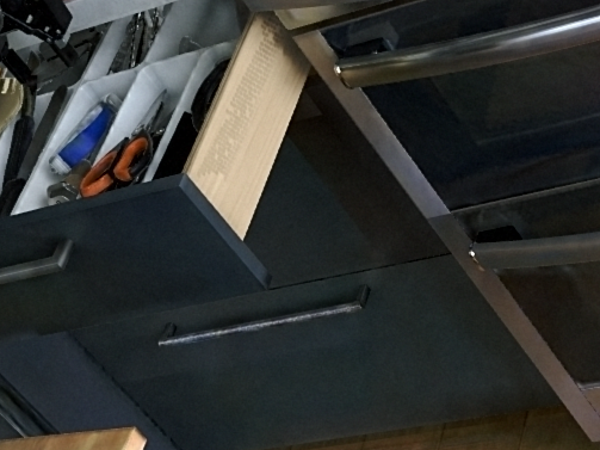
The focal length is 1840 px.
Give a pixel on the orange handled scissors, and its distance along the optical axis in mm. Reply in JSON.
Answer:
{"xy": [125, 153], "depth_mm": 2024}

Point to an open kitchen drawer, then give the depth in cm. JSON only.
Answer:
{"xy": [37, 265], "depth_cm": 191.0}

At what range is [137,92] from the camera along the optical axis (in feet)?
7.035

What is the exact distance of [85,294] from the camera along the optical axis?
6.502ft

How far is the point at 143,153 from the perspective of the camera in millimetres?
1999

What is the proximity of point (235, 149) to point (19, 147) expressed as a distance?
0.383m

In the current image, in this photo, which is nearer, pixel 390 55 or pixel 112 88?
pixel 390 55

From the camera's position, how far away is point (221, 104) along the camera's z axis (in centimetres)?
192.7

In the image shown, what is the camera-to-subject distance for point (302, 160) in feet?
7.334

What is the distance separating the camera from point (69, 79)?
2346mm

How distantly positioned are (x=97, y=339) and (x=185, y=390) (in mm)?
149

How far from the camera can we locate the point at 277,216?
2328mm

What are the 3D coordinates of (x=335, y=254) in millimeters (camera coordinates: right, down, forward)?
(46, 38, 2353)

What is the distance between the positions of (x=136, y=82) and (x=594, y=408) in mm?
729

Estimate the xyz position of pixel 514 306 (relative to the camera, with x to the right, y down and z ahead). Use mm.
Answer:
(263, 100, 2247)

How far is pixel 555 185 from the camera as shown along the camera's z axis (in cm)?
206.3

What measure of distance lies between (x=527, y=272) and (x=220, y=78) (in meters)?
0.441
